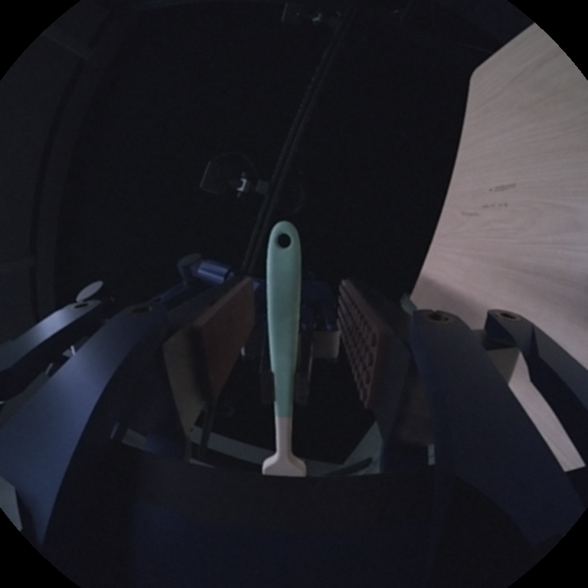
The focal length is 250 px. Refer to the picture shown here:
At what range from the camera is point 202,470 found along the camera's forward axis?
0.016m

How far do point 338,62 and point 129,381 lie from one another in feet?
4.761

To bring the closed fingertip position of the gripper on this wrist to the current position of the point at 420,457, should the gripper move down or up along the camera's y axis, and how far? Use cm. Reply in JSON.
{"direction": "down", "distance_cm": 2.9}

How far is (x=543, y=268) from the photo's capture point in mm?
141

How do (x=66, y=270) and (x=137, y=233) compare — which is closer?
(x=137, y=233)

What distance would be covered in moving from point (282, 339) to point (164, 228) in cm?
121.1

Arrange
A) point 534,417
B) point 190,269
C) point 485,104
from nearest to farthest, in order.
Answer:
1. point 534,417
2. point 485,104
3. point 190,269

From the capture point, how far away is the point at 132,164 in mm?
1024

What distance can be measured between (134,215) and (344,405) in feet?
5.124

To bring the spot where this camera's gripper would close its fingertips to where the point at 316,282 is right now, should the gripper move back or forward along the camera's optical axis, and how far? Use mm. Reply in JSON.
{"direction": "forward", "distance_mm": 200}

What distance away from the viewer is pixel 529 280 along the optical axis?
15.6 centimetres

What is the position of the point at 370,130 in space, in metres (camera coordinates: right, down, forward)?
(0.353, -0.757, 0.951)

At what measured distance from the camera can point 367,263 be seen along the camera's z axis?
111.9cm

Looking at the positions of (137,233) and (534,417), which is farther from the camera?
(137,233)

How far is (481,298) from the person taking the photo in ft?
0.724

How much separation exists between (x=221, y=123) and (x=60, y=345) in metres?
1.272

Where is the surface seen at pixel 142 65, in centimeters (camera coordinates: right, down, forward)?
(-89.1, -134.7, 83.3)

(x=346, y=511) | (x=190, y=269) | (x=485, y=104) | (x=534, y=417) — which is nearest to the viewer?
(x=346, y=511)

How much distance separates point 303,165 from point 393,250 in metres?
0.562

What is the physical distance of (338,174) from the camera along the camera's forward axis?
1017 millimetres

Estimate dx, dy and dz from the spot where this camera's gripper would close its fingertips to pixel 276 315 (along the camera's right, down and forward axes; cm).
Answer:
(-0.9, 0.6, 1.5)

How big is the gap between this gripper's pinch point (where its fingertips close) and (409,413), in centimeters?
6.9

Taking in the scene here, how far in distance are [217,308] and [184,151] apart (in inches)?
49.82

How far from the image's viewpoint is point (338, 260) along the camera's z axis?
1.125m

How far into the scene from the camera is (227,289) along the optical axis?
77mm

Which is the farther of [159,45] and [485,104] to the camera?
[159,45]

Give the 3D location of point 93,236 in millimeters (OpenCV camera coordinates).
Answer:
(-1210, -348, 1139)
